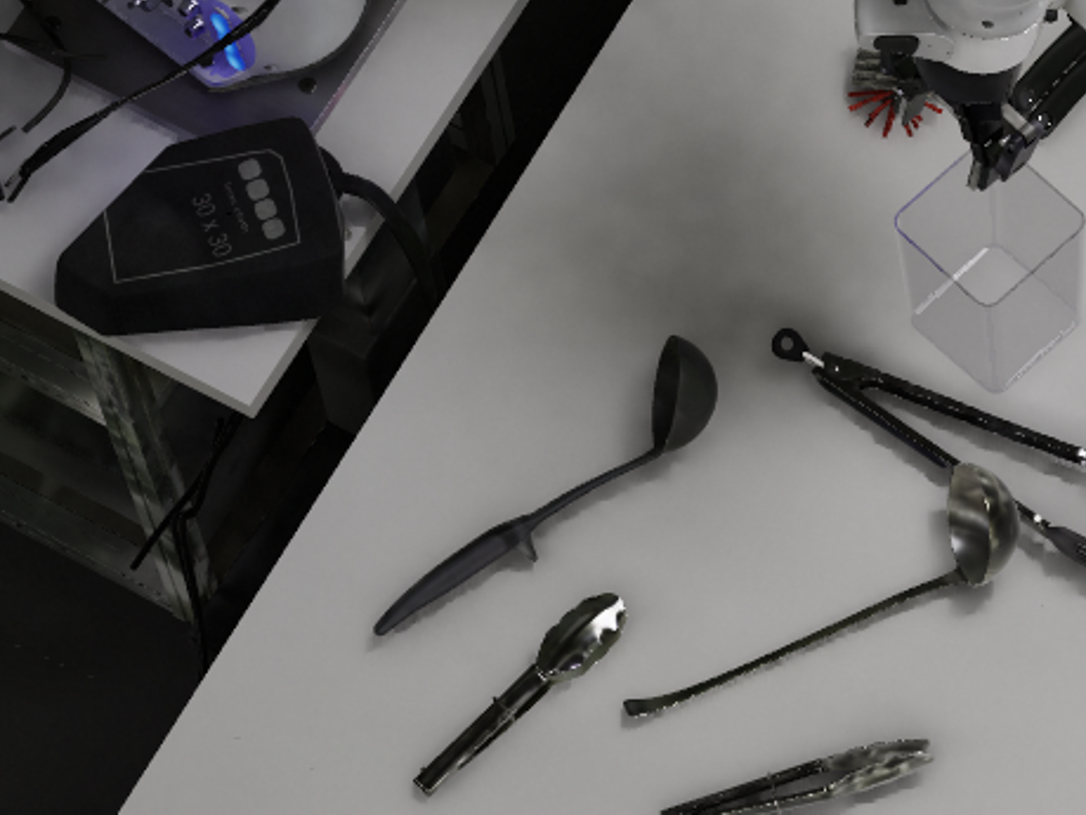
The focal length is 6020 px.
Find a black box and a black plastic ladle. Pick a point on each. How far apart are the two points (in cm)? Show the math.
Black box: pixel (190, 270), depth ≈ 446.9 cm
Black plastic ladle: pixel (681, 360), depth ≈ 441.0 cm
Difference in the image plane ≈ 37.1 cm
Depth difference = 446.9 − 441.0 = 5.9 cm
Distance = √(difference in the image plane² + depth difference²) = √(37.1² + 5.9²) = 37.6 cm
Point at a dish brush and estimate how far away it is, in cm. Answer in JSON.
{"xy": [888, 88], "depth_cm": 456.9}
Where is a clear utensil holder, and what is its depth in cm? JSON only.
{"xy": [964, 275], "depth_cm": 452.0}
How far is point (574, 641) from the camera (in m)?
4.382
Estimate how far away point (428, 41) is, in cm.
462.1
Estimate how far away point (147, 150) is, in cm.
459.5
